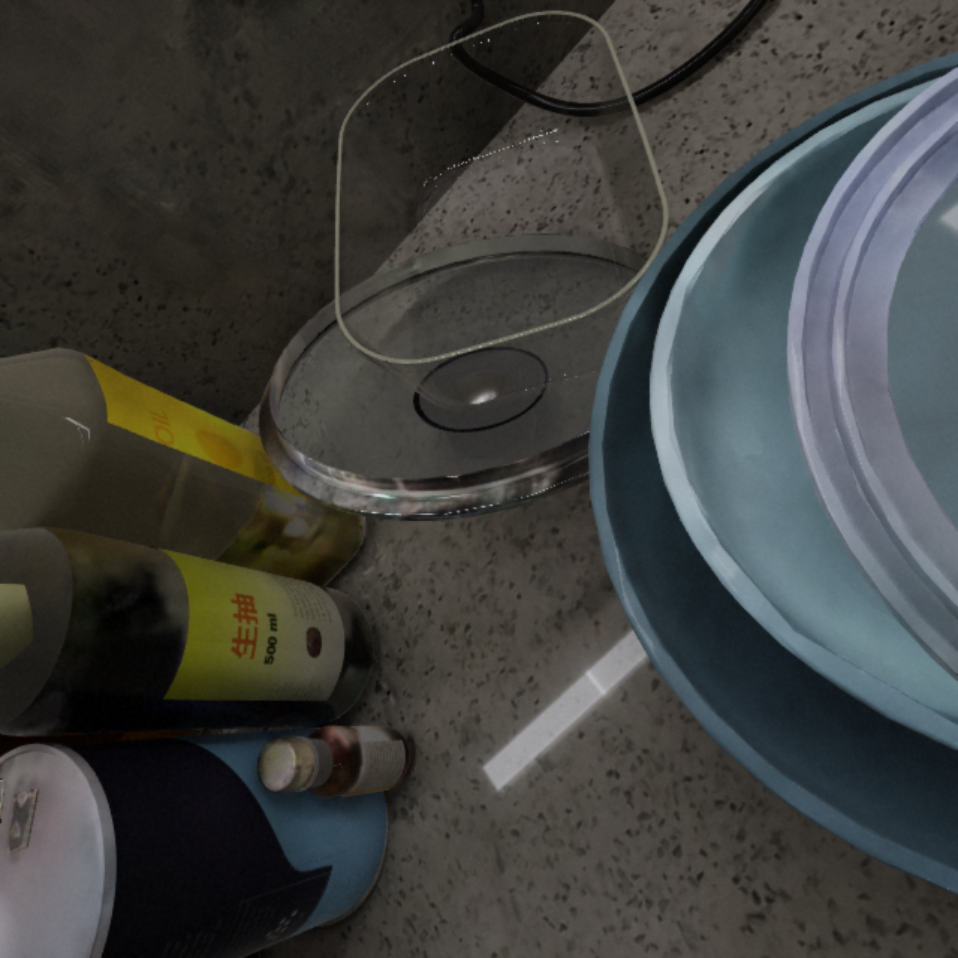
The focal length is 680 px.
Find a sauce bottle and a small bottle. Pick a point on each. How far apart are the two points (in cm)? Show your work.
Sauce bottle: at (123, 663), depth ≈ 21.9 cm
Small bottle: at (337, 747), depth ≈ 27.2 cm
Difference in the image plane ≈ 7.5 cm
Depth difference = 27.2 - 21.9 = 5.3 cm
Distance = sqrt(difference in the image plane^2 + depth difference^2) = sqrt(7.5^2 + 5.3^2) = 9.2 cm
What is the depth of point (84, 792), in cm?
20.9
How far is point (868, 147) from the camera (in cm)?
16.1
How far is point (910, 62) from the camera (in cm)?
29.7
